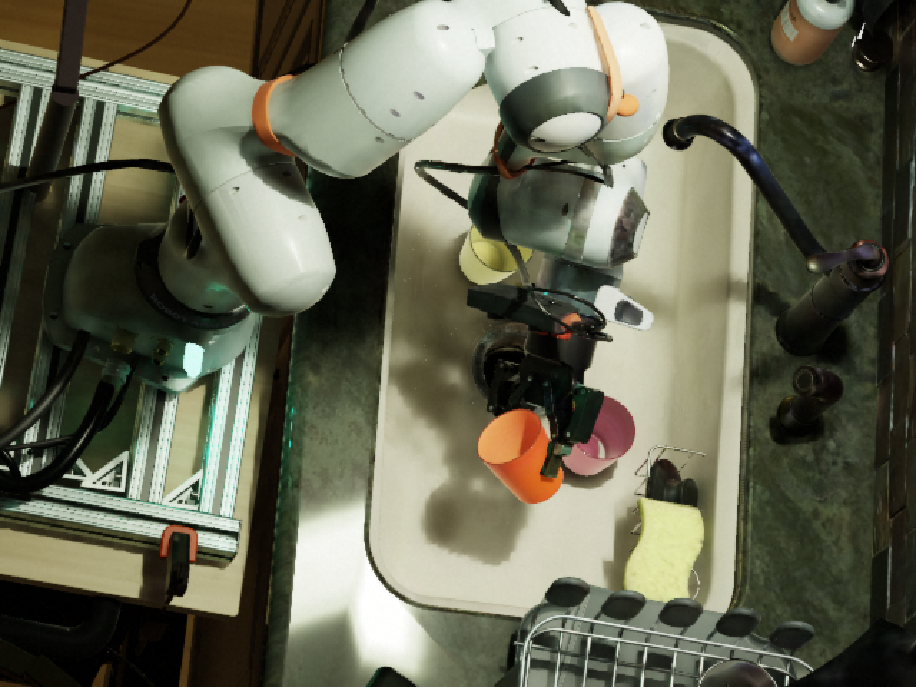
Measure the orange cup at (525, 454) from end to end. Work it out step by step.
Real size ≈ 10.3 cm
Edges: (492, 419), (558, 489)
Size in the image = √((558 − 492)² + (489 − 419)²) = 96 px
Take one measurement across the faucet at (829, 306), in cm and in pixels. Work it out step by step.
Real size ≈ 4.8 cm
Edges: (811, 288), (843, 320)
Size in the image = √((843 − 811)² + (320 − 288)²) = 45 px
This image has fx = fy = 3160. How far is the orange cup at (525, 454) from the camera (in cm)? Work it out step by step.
Depth = focal length × real size ÷ size in the image = 3160 × 10.3 ÷ 96 = 339.0 cm
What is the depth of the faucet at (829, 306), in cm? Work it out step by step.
Depth = focal length × real size ÷ size in the image = 3160 × 4.8 ÷ 45 = 337.1 cm
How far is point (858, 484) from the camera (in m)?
3.42
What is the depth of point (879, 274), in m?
3.25
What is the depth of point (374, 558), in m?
3.29
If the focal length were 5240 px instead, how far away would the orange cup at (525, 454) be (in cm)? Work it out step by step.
Depth = focal length × real size ÷ size in the image = 5240 × 10.3 ÷ 96 = 562.2 cm
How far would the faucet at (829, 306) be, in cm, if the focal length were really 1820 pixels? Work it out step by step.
Depth = focal length × real size ÷ size in the image = 1820 × 4.8 ÷ 45 = 194.1 cm
